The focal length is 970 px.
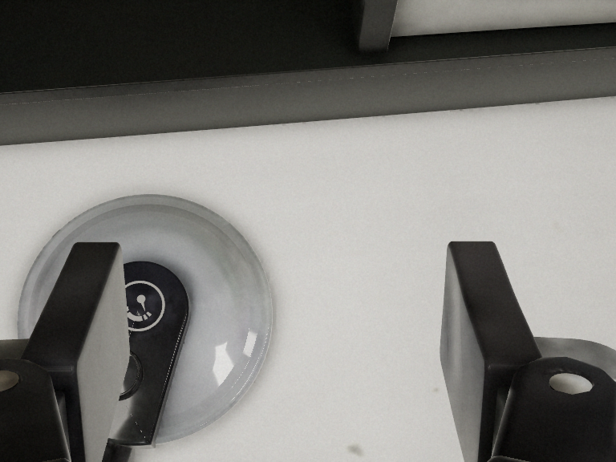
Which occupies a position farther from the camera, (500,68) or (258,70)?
(500,68)

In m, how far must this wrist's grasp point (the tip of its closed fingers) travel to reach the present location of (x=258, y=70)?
0.31

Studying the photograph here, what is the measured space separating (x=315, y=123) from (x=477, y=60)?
107 mm

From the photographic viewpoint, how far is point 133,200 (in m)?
0.51

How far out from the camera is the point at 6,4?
1.510 ft

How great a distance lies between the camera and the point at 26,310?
49.0 centimetres

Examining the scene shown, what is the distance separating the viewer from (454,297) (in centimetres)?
14.2

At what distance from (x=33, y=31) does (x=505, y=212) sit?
0.26 meters

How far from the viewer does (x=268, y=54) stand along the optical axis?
0.46 metres

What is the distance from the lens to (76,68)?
451mm

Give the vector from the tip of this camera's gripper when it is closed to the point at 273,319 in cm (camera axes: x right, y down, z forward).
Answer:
(-1.4, 3.6, 34.3)

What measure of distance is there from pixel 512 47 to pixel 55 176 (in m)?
0.25

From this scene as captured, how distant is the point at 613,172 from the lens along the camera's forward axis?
0.53 m

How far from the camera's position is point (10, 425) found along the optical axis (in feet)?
0.33

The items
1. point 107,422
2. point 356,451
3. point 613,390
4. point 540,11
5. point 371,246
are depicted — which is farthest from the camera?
point 371,246

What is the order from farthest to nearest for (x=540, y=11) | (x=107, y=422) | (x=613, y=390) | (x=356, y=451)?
1. (x=356, y=451)
2. (x=540, y=11)
3. (x=107, y=422)
4. (x=613, y=390)

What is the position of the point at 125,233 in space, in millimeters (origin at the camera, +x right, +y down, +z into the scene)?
(-94, 1, 497)

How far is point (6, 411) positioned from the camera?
0.10 meters

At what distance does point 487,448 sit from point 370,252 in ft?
1.28

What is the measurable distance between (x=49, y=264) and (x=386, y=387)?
18.4cm

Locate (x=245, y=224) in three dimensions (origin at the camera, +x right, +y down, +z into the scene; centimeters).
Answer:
(-3.3, -0.4, 51.4)

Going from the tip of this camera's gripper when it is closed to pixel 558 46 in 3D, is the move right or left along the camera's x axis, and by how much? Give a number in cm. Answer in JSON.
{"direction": "right", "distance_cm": 12.2}

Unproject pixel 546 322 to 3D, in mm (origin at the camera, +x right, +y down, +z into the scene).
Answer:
(123, 47, 501)

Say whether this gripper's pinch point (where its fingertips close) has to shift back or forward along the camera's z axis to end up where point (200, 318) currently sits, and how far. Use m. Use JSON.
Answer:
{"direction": "forward", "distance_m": 0.327}

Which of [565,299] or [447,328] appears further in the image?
[565,299]

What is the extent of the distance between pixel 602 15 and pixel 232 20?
0.17 m

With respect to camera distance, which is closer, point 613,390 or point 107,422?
point 613,390
